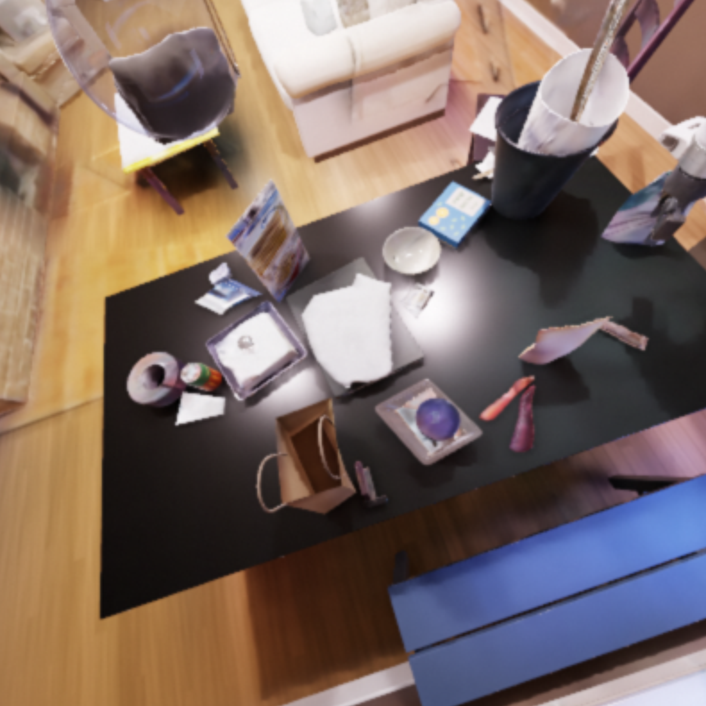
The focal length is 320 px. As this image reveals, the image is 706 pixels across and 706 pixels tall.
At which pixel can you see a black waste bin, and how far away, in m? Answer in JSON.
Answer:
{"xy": [526, 177], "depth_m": 0.802}

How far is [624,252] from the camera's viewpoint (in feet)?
2.912

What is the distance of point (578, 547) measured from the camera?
946 millimetres

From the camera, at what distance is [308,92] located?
1.783m

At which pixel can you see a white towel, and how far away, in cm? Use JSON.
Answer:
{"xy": [360, 308], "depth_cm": 90.3}

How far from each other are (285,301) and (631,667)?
1.418 m

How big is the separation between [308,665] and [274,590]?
0.943 feet

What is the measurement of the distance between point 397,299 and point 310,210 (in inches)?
58.51

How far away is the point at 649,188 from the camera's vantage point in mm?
758

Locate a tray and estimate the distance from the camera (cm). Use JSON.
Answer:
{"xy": [299, 347], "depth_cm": 92.9}

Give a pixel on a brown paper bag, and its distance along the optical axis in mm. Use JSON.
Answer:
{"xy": [304, 449], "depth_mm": 849}

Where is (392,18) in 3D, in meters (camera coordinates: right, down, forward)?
(0.220, -1.888, 1.672)

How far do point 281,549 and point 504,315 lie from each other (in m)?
0.835

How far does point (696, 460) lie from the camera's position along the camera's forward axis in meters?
1.337

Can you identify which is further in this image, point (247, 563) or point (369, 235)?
point (369, 235)

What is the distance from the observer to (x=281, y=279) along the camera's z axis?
0.968 m

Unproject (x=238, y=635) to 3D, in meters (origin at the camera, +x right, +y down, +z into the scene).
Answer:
(-0.479, 1.169, 1.400)

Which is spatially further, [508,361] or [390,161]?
[390,161]

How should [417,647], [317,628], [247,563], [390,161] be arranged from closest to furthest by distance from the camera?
[247,563], [417,647], [317,628], [390,161]

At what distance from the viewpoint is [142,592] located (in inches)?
31.60

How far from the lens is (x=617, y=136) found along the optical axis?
6.310 feet
